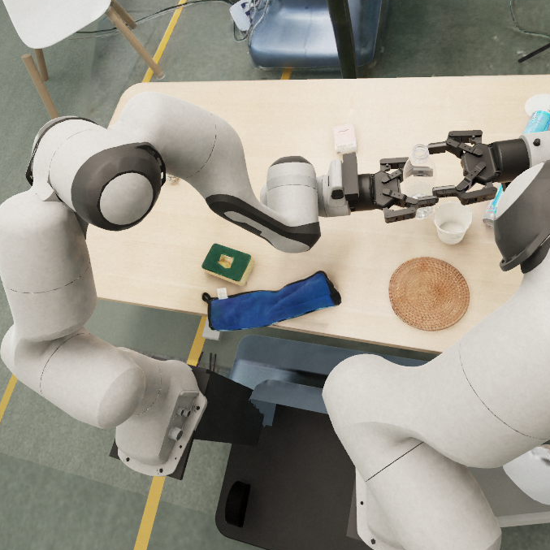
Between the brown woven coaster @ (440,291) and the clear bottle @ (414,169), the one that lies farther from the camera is the brown woven coaster.
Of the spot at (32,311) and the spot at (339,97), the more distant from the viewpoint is the spot at (339,97).
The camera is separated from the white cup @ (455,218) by 39.7 inches.
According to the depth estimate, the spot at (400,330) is 38.7 inches from the camera.
